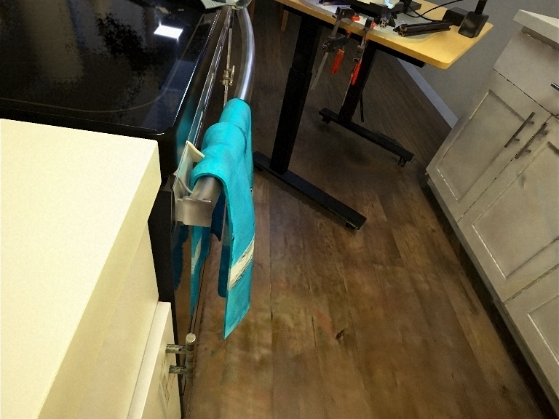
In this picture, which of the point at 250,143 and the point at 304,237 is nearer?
the point at 250,143

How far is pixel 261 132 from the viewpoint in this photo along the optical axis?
6.412 feet

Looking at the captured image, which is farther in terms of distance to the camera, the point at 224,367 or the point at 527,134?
the point at 527,134

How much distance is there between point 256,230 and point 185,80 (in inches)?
43.83

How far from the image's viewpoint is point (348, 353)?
3.533ft

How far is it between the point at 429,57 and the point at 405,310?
2.980 ft

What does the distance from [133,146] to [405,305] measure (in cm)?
128.6

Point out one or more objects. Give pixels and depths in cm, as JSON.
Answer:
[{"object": "drawer", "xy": [538, 62], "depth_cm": 118.3}, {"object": "cabinet door", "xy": [493, 145], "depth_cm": 135.5}, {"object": "bright blue towel", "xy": [221, 153], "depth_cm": 32.5}]

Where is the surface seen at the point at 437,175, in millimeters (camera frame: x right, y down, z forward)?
(853, -182, 1689)

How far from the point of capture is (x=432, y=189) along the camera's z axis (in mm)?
1778

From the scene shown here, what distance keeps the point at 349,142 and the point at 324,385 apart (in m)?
1.516

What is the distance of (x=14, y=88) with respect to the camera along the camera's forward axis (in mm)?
232

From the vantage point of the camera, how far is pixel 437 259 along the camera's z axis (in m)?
1.477

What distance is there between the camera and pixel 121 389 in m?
0.248

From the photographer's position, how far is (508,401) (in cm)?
106.9

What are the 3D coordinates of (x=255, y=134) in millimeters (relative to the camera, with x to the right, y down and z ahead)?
(-145, -458, 1924)

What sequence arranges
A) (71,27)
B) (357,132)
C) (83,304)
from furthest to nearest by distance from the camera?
(357,132) → (71,27) → (83,304)

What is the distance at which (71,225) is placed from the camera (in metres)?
0.155
